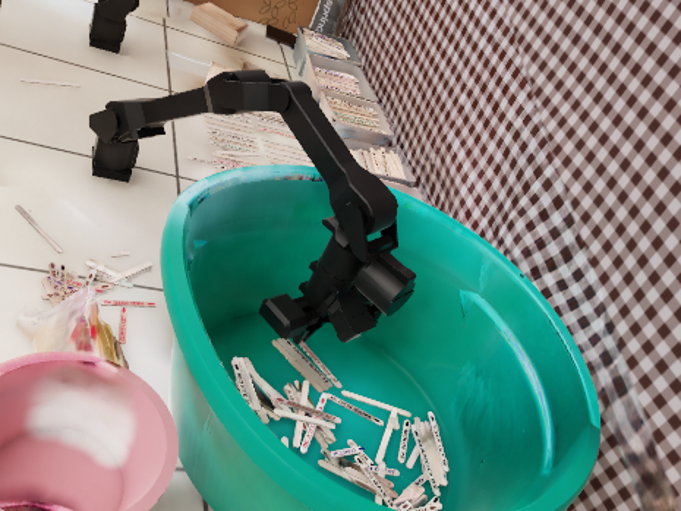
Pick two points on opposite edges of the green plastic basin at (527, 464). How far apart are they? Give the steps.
Physical size ≈ 54.6 cm
Edges: (170, 378), (580, 352)
Size in the image = √((580 − 170)² + (378 − 352)²) = 411 px
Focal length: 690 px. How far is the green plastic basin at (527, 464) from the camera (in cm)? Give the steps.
Distance from the camera = focal length × physical size / size in the image = 690 × 54.6 / 411 = 91.7 cm
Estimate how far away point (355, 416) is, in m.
1.03
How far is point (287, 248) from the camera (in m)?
1.01
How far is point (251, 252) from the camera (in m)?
0.98
